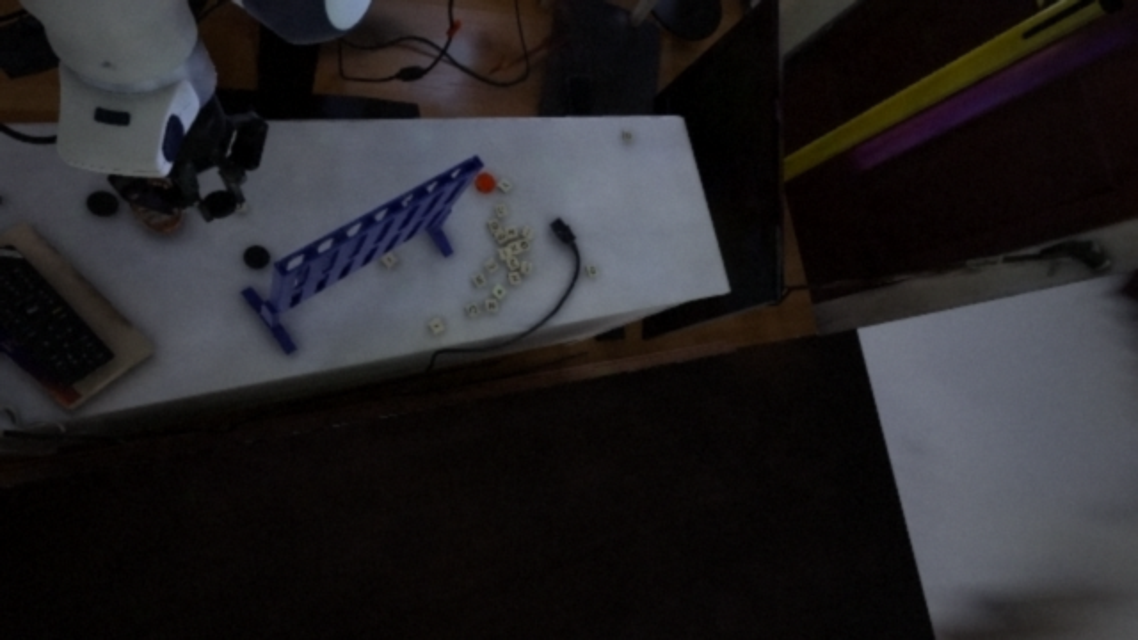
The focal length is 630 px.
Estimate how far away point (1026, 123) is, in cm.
154.0
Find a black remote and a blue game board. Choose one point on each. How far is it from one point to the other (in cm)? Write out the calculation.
Black remote: pixel (47, 329), depth ≈ 67.2 cm
Blue game board: pixel (361, 248), depth ≈ 71.9 cm
Difference across the image ≈ 33.6 cm
Depth difference = 71.9 - 67.2 = 4.7 cm
Straight-line distance = √(difference across the image² + depth difference²) = √(33.6² + 4.7²) = 33.9 cm
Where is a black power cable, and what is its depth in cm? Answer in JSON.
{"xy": [560, 233], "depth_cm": 102.7}
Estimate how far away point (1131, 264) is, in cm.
139.0
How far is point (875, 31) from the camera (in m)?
1.860
